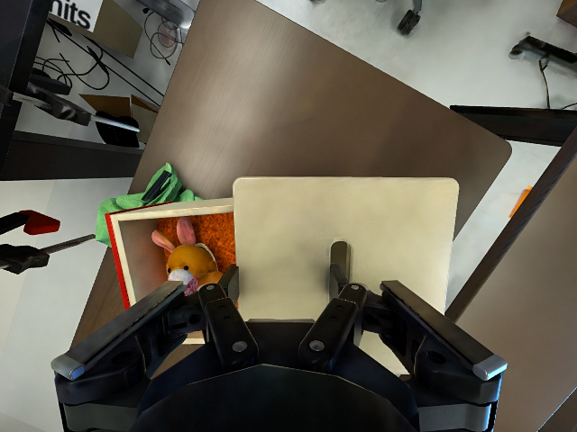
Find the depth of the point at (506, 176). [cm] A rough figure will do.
roughly 99 centimetres
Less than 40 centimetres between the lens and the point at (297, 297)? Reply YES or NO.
YES
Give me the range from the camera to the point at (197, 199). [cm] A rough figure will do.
roughly 32 centimetres
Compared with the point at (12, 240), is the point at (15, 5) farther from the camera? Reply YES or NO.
NO
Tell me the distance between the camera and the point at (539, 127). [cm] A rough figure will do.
roughly 28 centimetres
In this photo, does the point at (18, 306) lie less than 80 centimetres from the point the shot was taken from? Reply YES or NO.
NO
